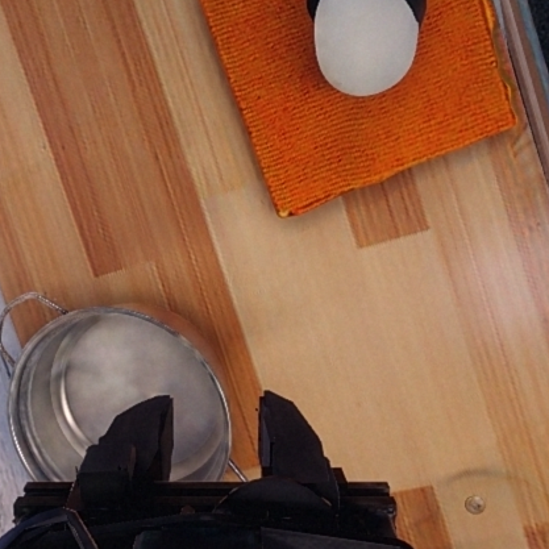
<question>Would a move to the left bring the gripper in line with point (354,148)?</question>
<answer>no</answer>
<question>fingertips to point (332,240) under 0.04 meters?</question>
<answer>no</answer>
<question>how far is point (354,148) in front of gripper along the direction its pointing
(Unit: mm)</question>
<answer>44 millimeters</answer>
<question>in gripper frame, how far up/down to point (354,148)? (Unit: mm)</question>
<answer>93 millimeters up</answer>
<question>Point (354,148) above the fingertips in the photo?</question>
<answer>yes</answer>
